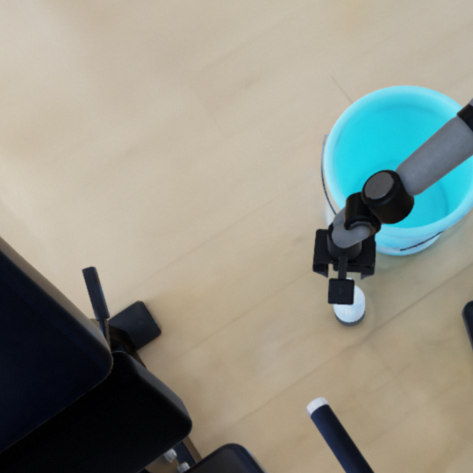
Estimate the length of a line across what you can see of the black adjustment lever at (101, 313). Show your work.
True span: about 10.9 cm
Edge pixels: (88, 267), (109, 341)
Apparent span = sqrt((109 - 88)^2 + (341 - 267)^2) = 77 px
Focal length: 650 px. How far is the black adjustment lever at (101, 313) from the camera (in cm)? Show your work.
Distance from the camera = focal length * true span / apparent span = 650 * 10.9 / 77 = 92.0 cm
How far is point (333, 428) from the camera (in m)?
0.88
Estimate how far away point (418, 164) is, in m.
0.93
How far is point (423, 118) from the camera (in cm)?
137.9
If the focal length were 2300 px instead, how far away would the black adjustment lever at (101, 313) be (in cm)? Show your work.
Distance from the camera = focal length * true span / apparent span = 2300 * 10.9 / 77 = 325.6 cm
